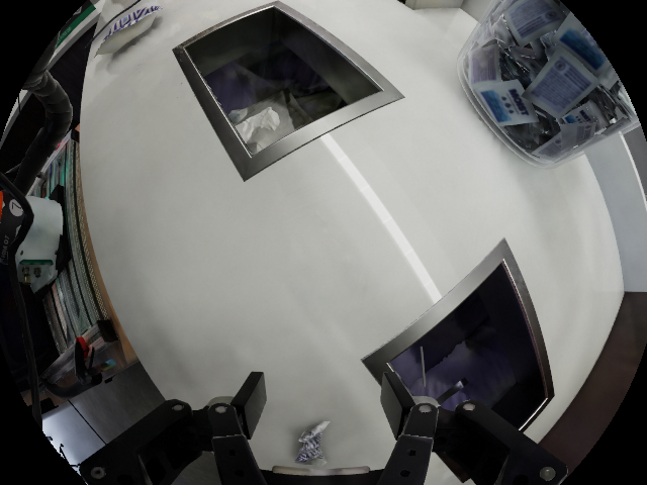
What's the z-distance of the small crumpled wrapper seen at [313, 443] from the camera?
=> It's roughly 152 millimeters from the lens.
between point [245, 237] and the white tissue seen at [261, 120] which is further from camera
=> Probably the white tissue seen at [261, 120].
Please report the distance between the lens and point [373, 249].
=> I'd say 187 millimeters.
